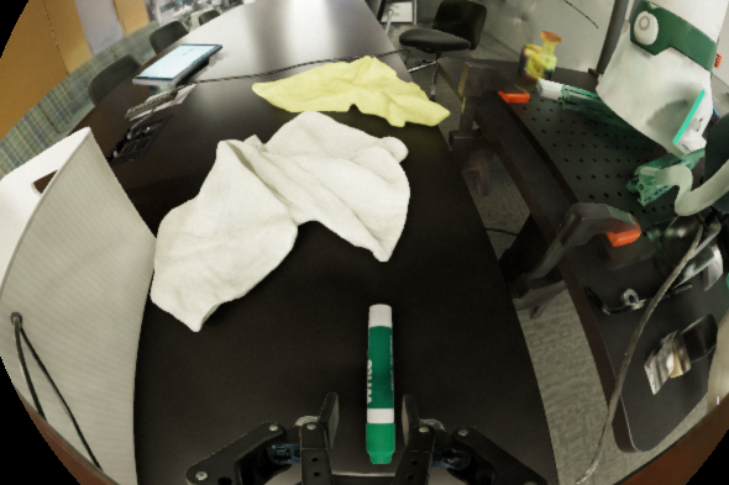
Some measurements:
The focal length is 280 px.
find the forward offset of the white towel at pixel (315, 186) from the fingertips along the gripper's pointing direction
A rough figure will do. 12 cm
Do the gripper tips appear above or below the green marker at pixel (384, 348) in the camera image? below
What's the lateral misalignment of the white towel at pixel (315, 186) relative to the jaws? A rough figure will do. left: 6 cm
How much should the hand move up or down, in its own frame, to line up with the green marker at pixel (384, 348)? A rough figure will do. up: 3 cm
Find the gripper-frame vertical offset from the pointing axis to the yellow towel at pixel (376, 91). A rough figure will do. up: 33 cm
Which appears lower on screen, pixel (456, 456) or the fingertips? pixel (456, 456)
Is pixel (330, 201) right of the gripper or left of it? left
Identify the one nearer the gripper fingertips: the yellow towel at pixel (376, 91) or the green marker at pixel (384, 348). the green marker
